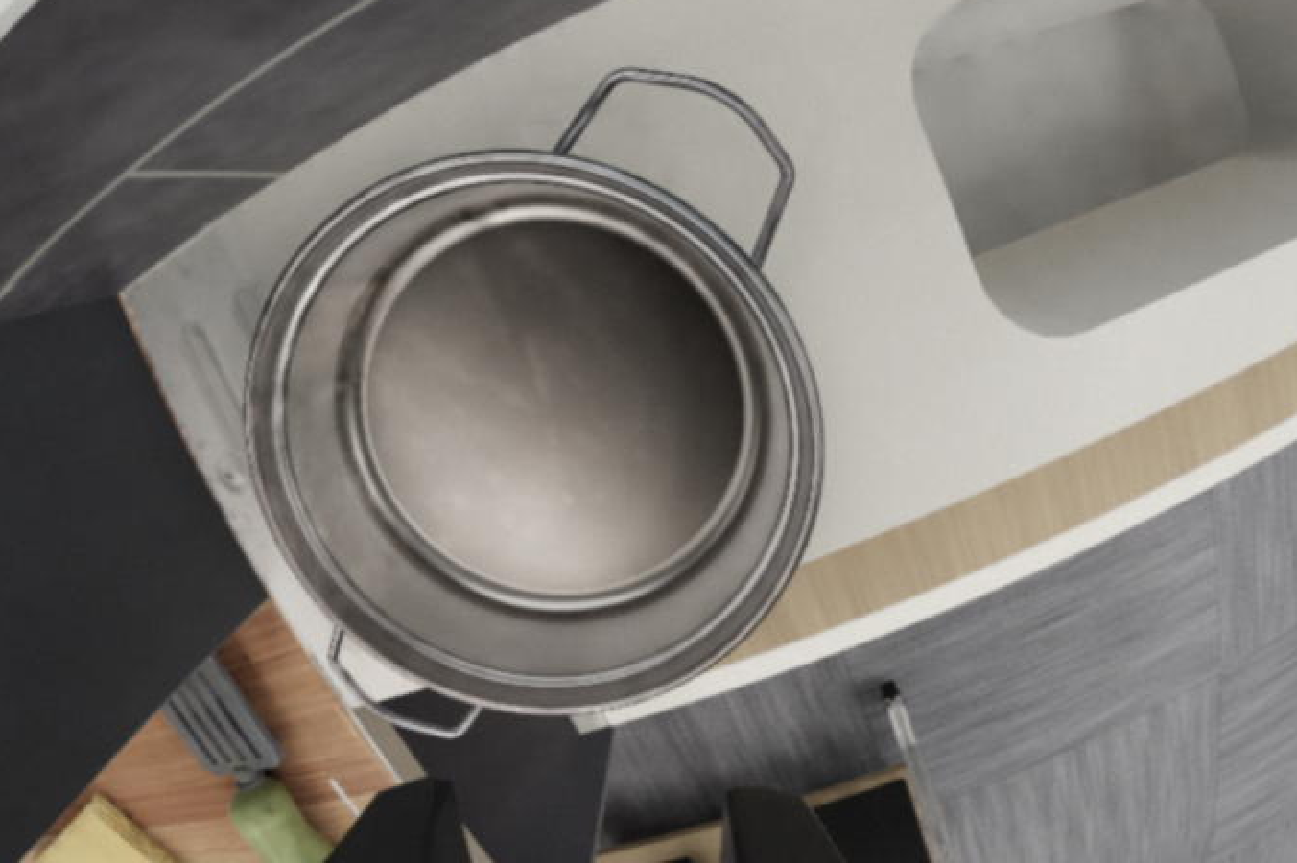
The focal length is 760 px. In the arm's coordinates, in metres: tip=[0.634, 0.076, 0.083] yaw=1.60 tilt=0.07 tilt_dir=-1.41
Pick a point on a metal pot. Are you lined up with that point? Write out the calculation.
Metal pot: pixel (428, 461)
Spot straight below the gripper: (654, 466)
Error right in the picture ≈ -0.041 m
Error up in the picture ≈ 0.042 m
Picture right, in the arm's axes = (cos(yaw), sin(yaw)) = (cos(1.60), sin(1.60)) = (-0.029, 1.000)
Picture up, in the arm's axes = (-sin(yaw), cos(yaw)) = (-1.000, -0.029)
Move = error right × picture right + error up × picture up = -0.041 × (-0.029, 1.000) + 0.042 × (-1.000, -0.029) = (-0.041, -0.042) m
Target = tip + move = (0.634, 0.076) + (-0.041, -0.042) = (0.593, 0.034) m
Distance to move = √((-0.041)² + (-0.042)²) = 0.059 m
Lined up (within 0.02 m)? 0.059 ≥ 0.02, so no
